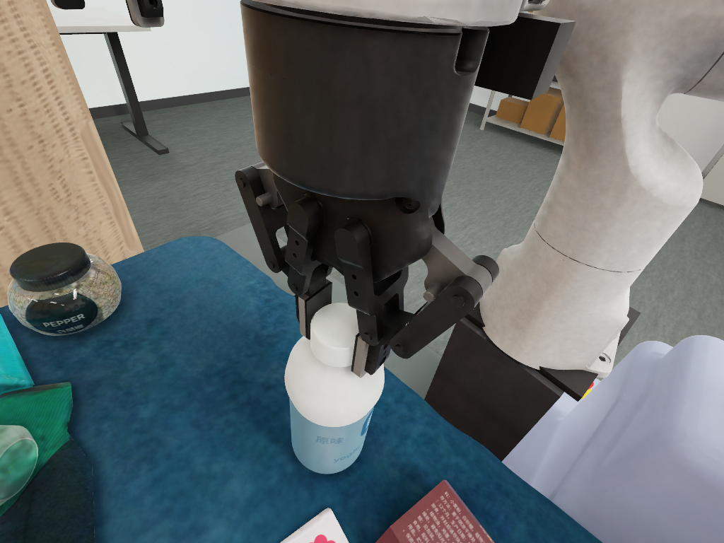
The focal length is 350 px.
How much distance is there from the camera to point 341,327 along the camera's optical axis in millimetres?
203

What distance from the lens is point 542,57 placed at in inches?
5.04

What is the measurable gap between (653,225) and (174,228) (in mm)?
1924

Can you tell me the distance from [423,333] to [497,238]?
6.550ft

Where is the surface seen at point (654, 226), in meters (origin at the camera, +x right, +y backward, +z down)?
(0.241, -0.285, -0.037)

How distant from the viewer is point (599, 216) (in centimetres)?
29.5

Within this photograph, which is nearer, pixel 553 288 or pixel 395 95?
pixel 395 95

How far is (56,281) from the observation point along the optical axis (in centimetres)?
33.9

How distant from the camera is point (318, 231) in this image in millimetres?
158

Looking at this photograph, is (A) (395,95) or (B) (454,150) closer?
(A) (395,95)

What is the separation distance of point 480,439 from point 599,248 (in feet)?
1.117

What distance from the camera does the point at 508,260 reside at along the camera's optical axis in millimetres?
412

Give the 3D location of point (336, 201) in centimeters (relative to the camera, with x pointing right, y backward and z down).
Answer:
(-1.1, -14.1, -2.8)

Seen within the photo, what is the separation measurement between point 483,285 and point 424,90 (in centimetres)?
7.0

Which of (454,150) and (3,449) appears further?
(3,449)

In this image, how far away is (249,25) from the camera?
0.304ft

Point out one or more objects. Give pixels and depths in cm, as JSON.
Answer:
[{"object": "glass jar", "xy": [66, 319], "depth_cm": 35.0}]

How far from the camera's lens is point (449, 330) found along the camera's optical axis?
142.7cm
